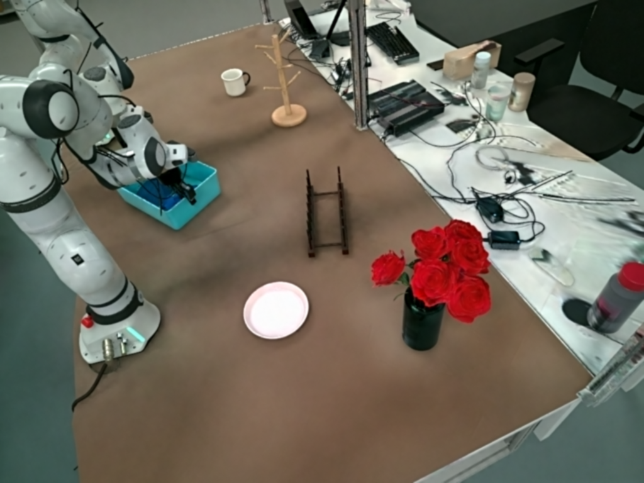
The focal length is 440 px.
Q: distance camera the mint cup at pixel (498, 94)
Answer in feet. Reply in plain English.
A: The range from the camera to the mint cup at pixel (498, 94) is 5.4 ft.
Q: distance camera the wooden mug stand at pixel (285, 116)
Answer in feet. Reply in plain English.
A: The range from the camera to the wooden mug stand at pixel (285, 116) is 6.1 ft.
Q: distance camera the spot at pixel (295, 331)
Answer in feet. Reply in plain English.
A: The range from the camera to the spot at pixel (295, 331) is 4.0 ft.
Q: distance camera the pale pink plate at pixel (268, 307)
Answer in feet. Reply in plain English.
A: The range from the camera to the pale pink plate at pixel (268, 307) is 4.2 ft.
